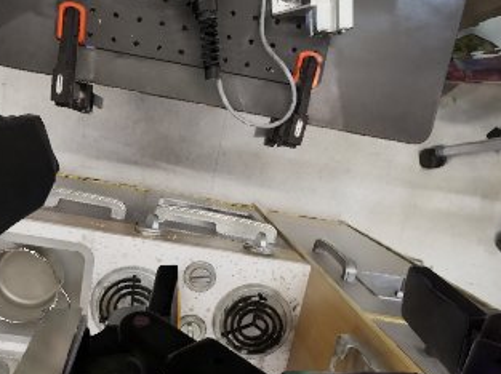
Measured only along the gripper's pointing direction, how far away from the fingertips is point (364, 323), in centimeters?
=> ~27.8 centimeters.
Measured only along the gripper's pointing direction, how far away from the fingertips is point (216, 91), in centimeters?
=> ~35.8 centimeters.
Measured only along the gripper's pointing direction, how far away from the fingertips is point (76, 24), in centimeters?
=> ~33.3 centimeters.
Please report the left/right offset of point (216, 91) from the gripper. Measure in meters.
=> Left 0.018 meters.
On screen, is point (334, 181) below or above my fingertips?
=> Above.
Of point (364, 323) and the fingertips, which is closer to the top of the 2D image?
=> The fingertips.
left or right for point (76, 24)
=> Left.
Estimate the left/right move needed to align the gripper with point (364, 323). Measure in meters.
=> Right 0.156 meters.
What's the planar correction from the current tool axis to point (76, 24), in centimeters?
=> Left 17.0 centimeters, then up 13.2 centimeters.
